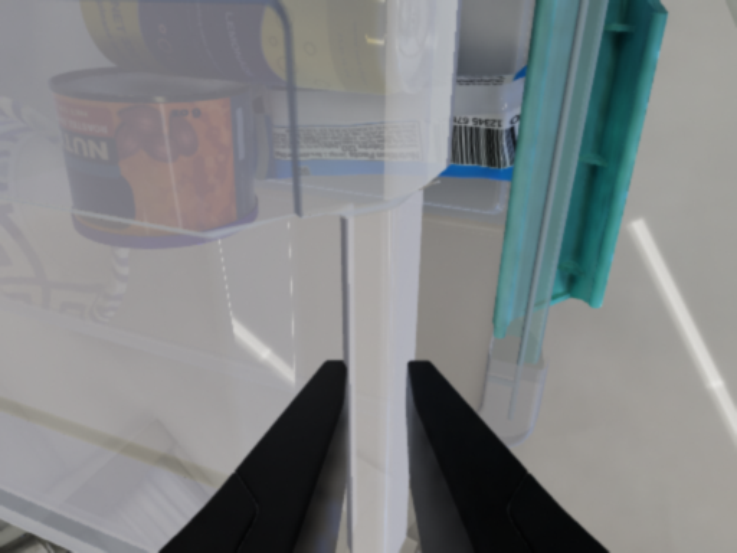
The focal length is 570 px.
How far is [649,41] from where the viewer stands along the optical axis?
123 millimetres

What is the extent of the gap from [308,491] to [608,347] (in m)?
0.241

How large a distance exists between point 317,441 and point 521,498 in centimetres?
2.7

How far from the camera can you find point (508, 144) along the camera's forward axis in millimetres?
232

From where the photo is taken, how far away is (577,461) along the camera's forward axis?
0.310m

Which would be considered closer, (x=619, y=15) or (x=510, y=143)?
(x=619, y=15)

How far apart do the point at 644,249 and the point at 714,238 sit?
0.027 metres

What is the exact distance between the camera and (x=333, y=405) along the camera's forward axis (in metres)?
0.087

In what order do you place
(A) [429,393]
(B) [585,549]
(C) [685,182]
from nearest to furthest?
1. (B) [585,549]
2. (A) [429,393]
3. (C) [685,182]

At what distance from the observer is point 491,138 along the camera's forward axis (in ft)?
0.759

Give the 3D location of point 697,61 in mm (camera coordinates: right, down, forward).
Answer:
(123, -81, 215)

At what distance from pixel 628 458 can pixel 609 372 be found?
5.3 centimetres

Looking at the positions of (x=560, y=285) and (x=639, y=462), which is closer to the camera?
(x=560, y=285)

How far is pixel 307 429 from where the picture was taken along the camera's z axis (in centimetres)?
8.1

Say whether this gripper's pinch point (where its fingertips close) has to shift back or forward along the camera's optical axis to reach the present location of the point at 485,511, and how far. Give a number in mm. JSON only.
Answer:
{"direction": "back", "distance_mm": 42}

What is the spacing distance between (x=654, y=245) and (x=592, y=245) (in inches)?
4.43

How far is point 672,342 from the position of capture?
263mm

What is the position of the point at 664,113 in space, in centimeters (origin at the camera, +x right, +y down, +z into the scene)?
(11.7, -6.4, 22.6)

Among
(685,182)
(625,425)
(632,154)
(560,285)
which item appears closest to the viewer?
(632,154)

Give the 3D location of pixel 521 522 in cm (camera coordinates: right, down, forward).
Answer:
(1.7, 2.7, 6.3)

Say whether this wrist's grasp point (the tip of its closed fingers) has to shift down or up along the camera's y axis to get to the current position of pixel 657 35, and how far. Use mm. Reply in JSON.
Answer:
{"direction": "up", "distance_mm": 72}

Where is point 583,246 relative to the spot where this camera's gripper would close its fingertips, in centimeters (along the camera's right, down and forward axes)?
(6.0, -2.8, 5.5)

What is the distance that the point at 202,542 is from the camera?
6.0 cm

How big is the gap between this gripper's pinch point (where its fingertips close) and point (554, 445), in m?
0.239

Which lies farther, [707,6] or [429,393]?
[707,6]

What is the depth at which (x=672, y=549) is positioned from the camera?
0.310m

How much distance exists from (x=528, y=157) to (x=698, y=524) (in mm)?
262
